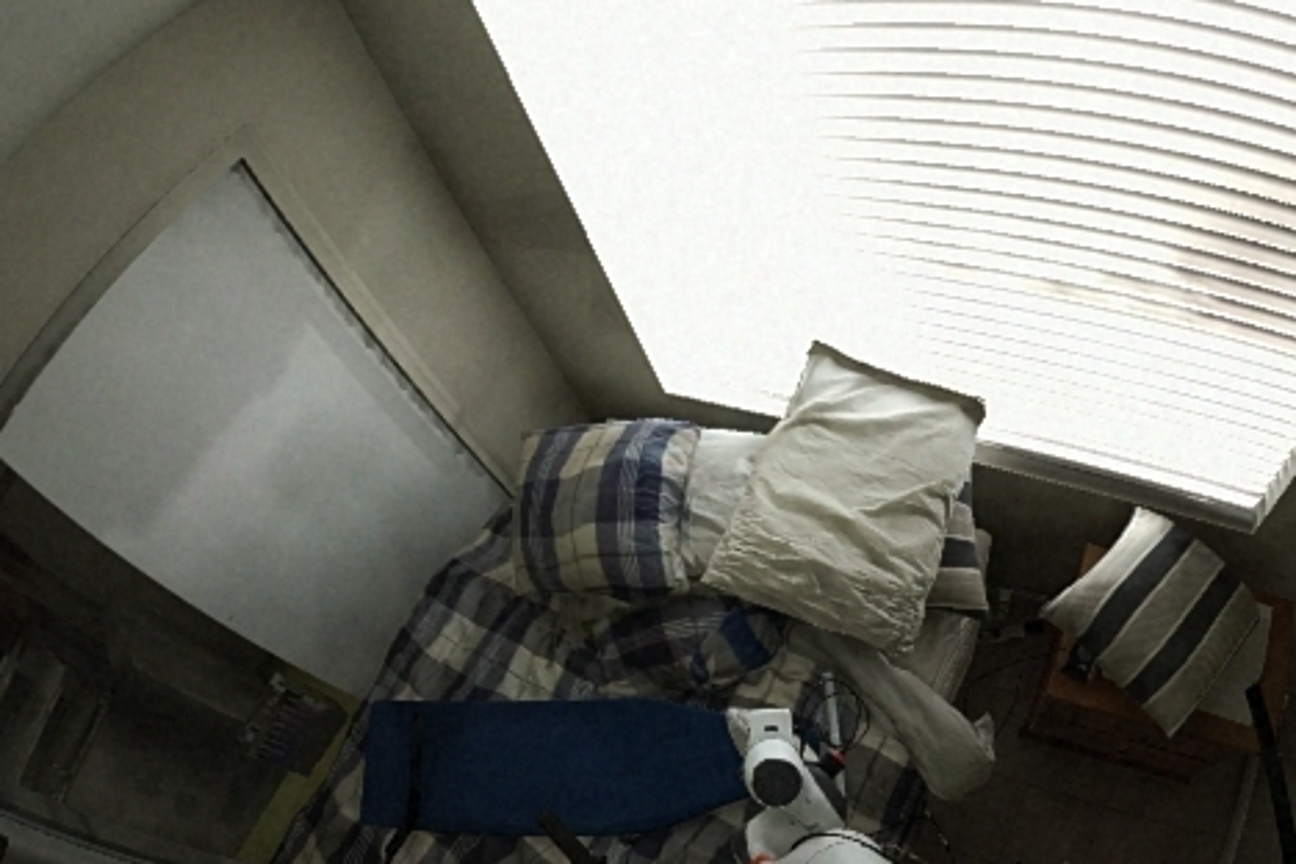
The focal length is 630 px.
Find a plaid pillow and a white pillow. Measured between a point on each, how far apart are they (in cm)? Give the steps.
Plaid pillow: at (588, 522), depth ≈ 146.4 cm
White pillow: at (870, 455), depth ≈ 136.3 cm
Offset across the image ≈ 66.2 cm
Depth offset = 146.4 − 136.3 = 10.1 cm
Total distance = √(offset across the image² + depth offset²) = √(66.2² + 10.1²) = 67.0 cm
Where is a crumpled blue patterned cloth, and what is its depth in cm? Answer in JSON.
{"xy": [732, 646], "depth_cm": 143.2}
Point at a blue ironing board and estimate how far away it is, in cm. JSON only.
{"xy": [630, 790], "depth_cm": 131.4}
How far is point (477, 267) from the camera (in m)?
1.856
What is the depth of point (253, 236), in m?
1.259
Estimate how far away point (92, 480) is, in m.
0.970
